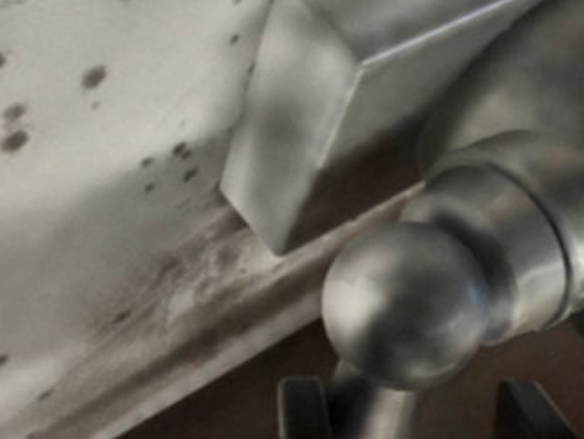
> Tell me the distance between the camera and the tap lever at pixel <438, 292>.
About 0.124 m
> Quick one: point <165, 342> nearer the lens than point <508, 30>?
No
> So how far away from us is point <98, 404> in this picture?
About 0.218 m
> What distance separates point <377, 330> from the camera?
About 0.125 m
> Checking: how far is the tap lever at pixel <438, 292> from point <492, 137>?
About 0.031 m
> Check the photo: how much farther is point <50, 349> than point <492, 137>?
About 0.032 m
